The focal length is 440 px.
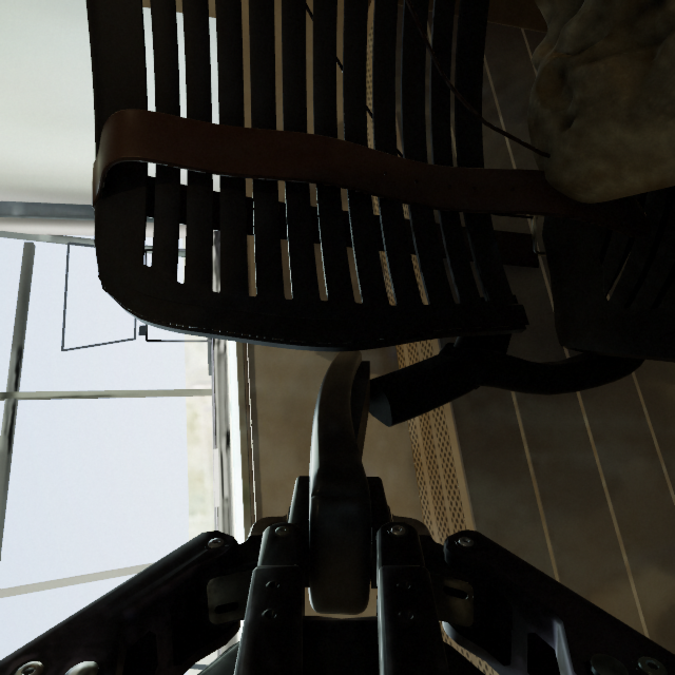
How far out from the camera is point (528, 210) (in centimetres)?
35.2

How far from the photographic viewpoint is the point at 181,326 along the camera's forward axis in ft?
1.019

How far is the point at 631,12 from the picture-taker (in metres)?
0.304

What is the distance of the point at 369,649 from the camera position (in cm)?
9.0

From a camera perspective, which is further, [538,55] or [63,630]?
[538,55]

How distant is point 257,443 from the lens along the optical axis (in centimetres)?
46.8

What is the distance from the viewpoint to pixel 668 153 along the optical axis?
0.876 feet

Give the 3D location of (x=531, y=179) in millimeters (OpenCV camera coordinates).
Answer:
(155, -127, 355)

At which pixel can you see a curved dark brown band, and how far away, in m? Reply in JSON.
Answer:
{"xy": [458, 194], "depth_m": 0.360}

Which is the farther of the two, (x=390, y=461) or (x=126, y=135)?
(x=390, y=461)

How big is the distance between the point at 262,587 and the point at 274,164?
0.974ft

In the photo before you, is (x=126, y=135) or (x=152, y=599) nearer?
(x=152, y=599)

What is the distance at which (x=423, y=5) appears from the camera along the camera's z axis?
35.4 centimetres

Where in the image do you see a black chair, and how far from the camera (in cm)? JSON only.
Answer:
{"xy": [579, 258], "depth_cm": 43.5}

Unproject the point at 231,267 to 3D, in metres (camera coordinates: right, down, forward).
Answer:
(-0.079, -0.052, 0.330)

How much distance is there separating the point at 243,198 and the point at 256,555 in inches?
11.23

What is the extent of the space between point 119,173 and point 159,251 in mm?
83

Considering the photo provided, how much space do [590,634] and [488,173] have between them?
1.117 feet

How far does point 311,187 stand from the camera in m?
0.592
